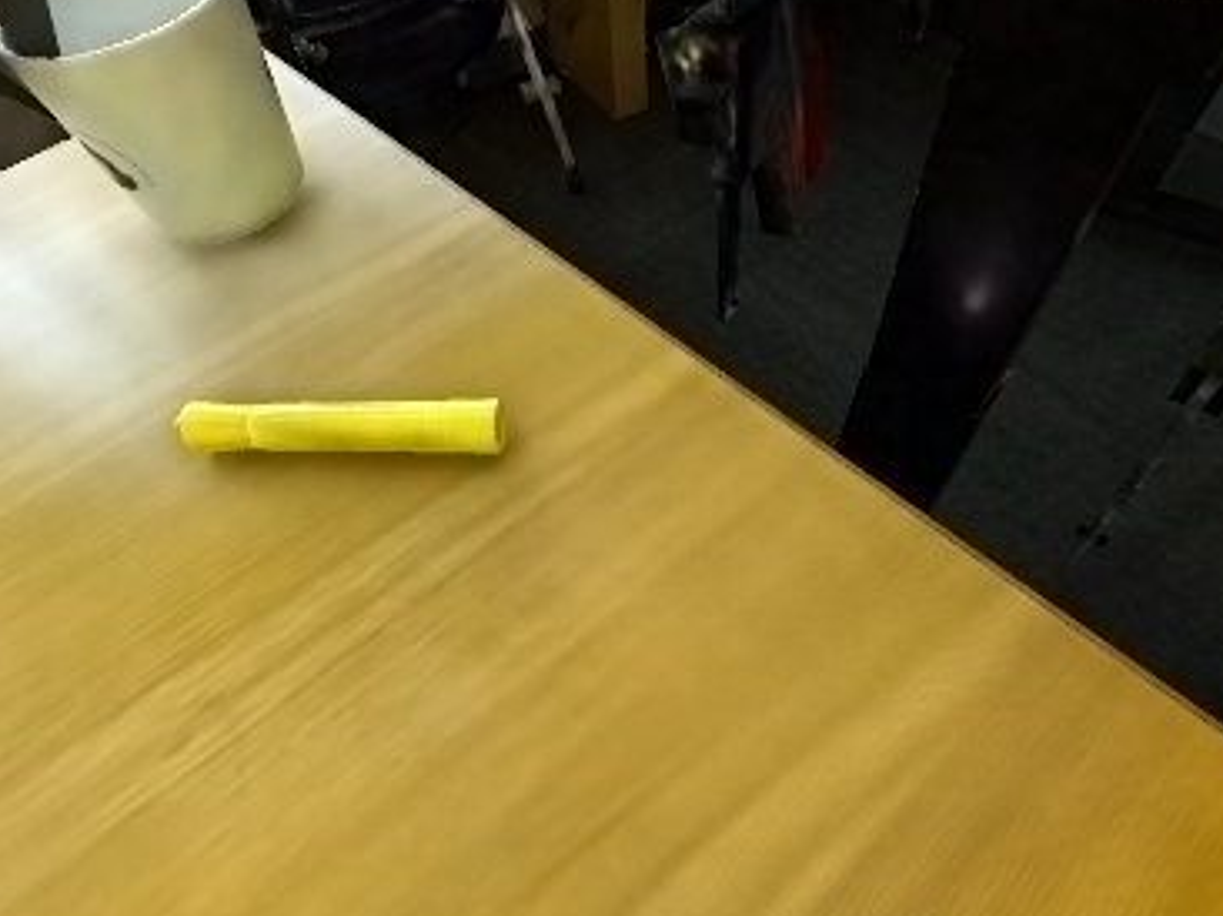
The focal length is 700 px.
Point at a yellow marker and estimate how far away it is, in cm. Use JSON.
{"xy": [385, 416], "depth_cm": 24.1}
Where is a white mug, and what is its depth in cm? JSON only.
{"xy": [168, 142], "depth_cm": 28.4}
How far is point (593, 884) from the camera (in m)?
0.175
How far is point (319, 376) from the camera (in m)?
0.280
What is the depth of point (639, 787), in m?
0.186
